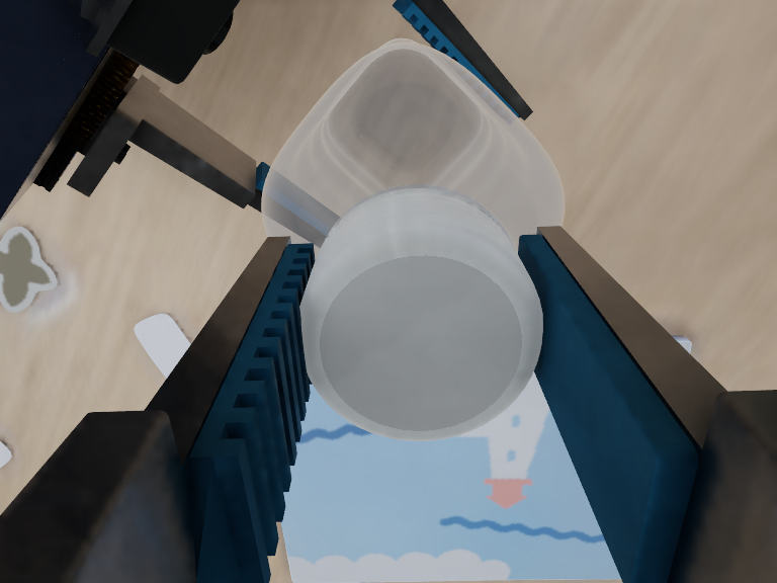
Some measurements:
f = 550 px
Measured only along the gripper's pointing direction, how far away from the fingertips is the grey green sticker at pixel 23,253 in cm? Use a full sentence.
Depth-wise, along the approach, the grey green sticker at pixel 23,253 lies in front of the fingers by 20.3 cm.
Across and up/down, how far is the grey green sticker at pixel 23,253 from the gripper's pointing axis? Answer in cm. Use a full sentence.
The alignment correction needed for the grey green sticker at pixel 23,253 in the gripper's frame is 20.6 cm left and 7.6 cm down.
